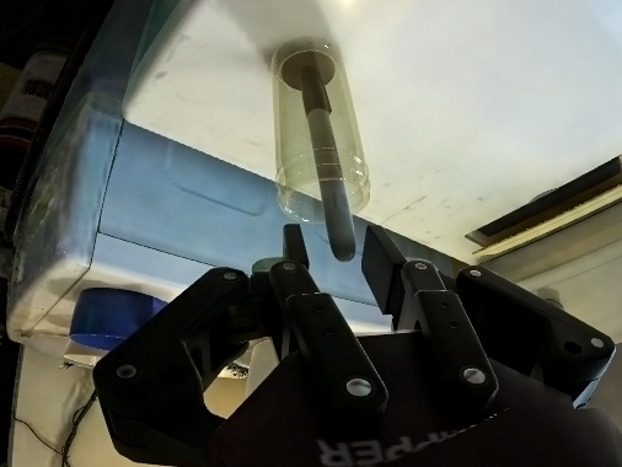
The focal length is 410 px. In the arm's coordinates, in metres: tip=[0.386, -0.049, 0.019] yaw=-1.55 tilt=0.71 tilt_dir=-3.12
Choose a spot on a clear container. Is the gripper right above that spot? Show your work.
Clear container: at (320, 132)
Going straight down, the gripper lands at: (326, 187)
Offset right in the picture ≈ -0.004 m
Offset up in the picture ≈ 0.014 m
Picture right, in the arm's axes = (cos(yaw), sin(yaw)) = (cos(-1.55), sin(-1.55)) = (0.021, -1.000)
Picture up, in the arm's axes = (-sin(yaw), cos(yaw)) = (1.000, 0.021)
Move = offset right × picture right + offset up × picture up = -0.004 × (0.021, -1.000) + 0.014 × (1.000, 0.021) = (0.014, 0.004) m
Goal = tip + move = (0.386, -0.049) + (0.014, 0.004) = (0.400, -0.045) m
Length of the move = √(0.014² + 0.004²) = 0.015 m
Lined up (within 0.02 m)? 0.015 < 0.02, so yes
